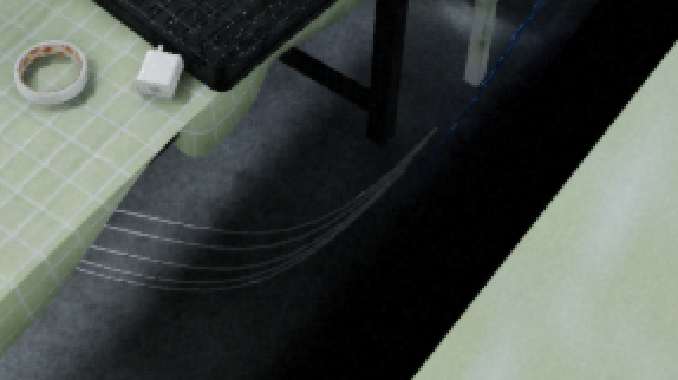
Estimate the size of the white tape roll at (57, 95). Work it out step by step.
Actual size ≈ 9.3 cm
Opposite edges: (14, 71), (87, 71)
Size in the image = 87 − 14 = 73 px
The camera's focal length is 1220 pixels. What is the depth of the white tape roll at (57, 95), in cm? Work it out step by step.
Distance from the camera = focal length × actual size / size in the image = 1220 × 9.3 / 73 = 155.4 cm
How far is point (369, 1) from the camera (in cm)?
250.6
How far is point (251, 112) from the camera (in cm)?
234.4
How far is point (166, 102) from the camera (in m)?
1.50
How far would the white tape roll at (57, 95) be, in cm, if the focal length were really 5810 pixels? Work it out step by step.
Distance from the camera = focal length × actual size / size in the image = 5810 × 9.3 / 73 = 740.2 cm
